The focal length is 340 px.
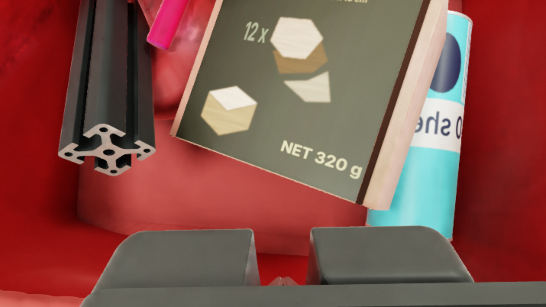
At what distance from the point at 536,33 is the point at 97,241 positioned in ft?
1.15

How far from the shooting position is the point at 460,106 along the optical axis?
244 mm

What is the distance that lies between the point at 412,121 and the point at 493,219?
9.9 centimetres

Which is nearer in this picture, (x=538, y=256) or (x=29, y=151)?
(x=538, y=256)

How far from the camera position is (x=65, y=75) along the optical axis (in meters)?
0.28

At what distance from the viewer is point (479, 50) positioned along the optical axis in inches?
10.88

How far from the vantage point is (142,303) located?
0.129ft

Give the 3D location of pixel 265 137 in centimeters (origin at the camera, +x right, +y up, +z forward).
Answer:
(-0.5, 1.0, 21.0)

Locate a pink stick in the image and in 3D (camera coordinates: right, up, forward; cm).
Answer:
(171, 21), at (-7.2, 9.5, 24.3)

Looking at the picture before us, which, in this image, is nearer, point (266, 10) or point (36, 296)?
point (36, 296)

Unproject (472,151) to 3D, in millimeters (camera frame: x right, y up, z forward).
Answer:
(166, 2, 281)

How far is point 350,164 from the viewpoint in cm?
18.5

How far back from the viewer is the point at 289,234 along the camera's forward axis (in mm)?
297

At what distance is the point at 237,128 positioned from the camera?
220mm

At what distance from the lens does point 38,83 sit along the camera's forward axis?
0.26 metres

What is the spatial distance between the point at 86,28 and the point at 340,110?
0.627ft

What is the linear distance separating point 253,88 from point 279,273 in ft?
0.47

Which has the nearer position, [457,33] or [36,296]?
[36,296]
